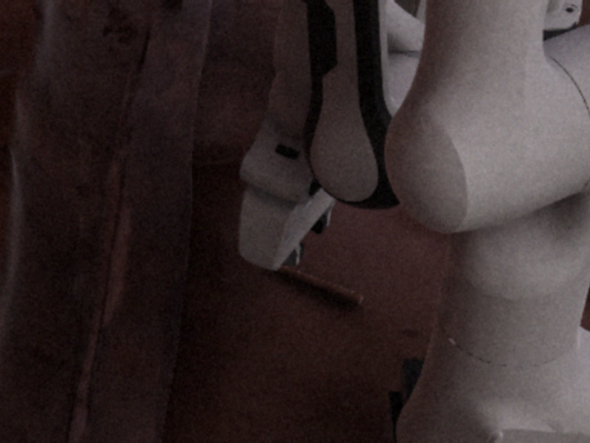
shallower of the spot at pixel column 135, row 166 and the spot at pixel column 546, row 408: the spot at pixel column 546, row 408
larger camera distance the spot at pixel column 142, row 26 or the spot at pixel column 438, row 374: the spot at pixel column 142, row 26
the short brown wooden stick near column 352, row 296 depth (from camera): 2.31 m
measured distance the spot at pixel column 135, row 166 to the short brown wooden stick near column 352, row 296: 0.25 m
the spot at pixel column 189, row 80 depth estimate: 2.50 m
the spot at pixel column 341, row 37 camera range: 1.97 m
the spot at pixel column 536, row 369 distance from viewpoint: 1.90 m
